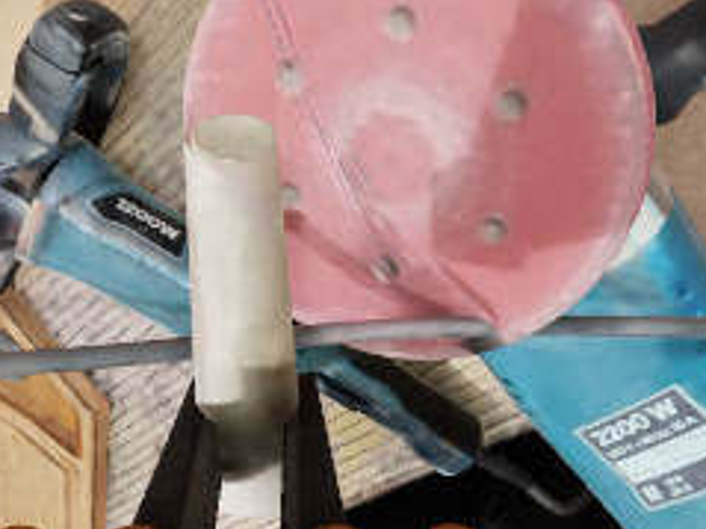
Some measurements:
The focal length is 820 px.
Input: Which one is closer to the lens, the surface at (474, 409) or the surface at (25, 418), in this image?
A. the surface at (474, 409)
B. the surface at (25, 418)
Output: A.
Input: Which one is closer to the lens, the surface at (462, 486) or the surface at (491, 391), in this image?
A. the surface at (491, 391)
B. the surface at (462, 486)
Output: A.
Input: Which one is closer to the lens, the surface at (78, 19) or the surface at (571, 258), in this image?
A. the surface at (571, 258)
B. the surface at (78, 19)
Output: A.
